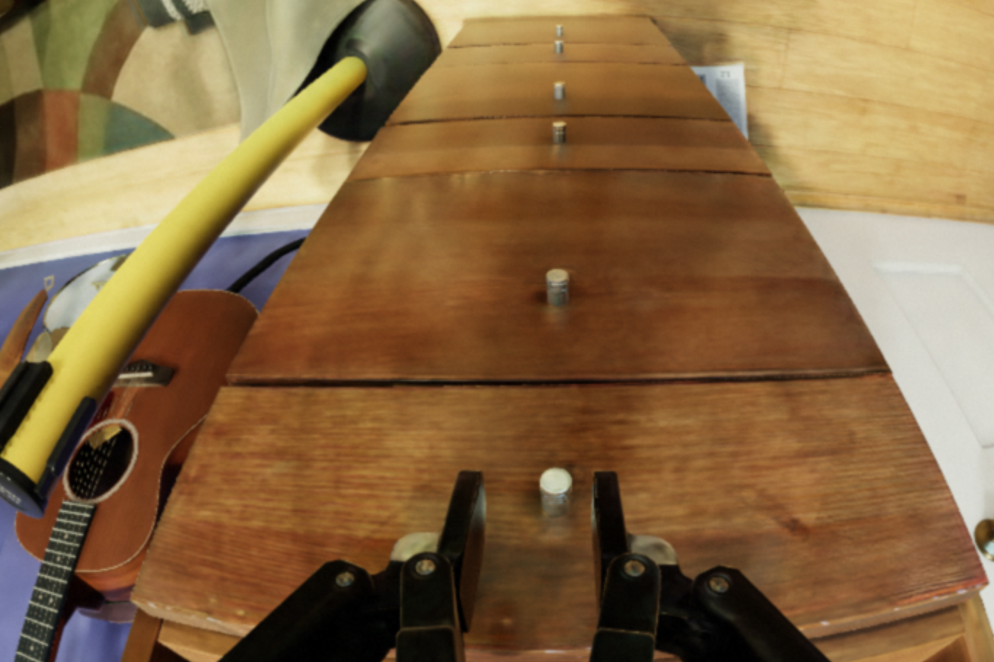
> what correction lines the end effector up with the spot at x=712, y=524? horizontal and vertical
Answer in centimeters. Round it. Return JSON. Use signs: + is right and down.
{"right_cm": 6, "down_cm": 4}
> Which vertical way does the arm shift, in its camera's picture, to aim straight at the drawer at x=482, y=291? Return JSON.
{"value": "up"}
> Does the end effector need a leftward or rightward shift to align with the drawer at x=482, y=291? Return JSON.
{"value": "left"}
> How far is it from the fingertips to the spot at x=387, y=380? Answer in centimeters. Round it. Return JSON.
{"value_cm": 13}
> Fingertips to the spot at x=705, y=444, what's the distance? Answer in centimeters. Round it. Return JSON.
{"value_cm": 9}
> How far to go forward till I'm level with the drawer at x=482, y=291? Answer in centimeters. Round it. Return JSON.
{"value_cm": 16}
